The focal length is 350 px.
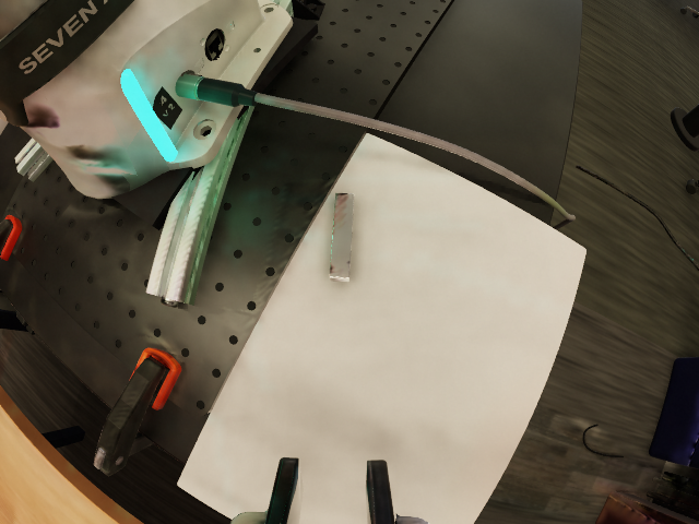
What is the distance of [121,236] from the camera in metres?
0.225

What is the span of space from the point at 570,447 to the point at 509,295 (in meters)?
1.009

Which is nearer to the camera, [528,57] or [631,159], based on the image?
[528,57]

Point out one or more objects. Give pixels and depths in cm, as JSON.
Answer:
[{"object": "short bar", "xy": [340, 260], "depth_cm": 21.6}]

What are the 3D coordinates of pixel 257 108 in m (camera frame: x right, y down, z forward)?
(-0.073, -0.121, 0.249)

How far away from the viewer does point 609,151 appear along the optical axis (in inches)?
42.27

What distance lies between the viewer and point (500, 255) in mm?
231

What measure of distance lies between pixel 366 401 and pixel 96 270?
22.2cm

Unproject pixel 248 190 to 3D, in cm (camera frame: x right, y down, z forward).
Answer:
(-7.1, -5.0, 23.3)

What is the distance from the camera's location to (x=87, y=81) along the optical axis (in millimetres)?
121

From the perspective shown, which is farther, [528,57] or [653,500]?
[653,500]

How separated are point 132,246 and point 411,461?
0.248 m

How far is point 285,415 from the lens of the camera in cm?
20.5

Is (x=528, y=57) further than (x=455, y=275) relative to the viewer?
Yes

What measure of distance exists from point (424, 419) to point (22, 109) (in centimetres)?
29.9

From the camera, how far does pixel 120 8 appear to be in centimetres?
11.0

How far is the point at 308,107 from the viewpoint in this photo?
17.3 centimetres

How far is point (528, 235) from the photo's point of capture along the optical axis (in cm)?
23.5
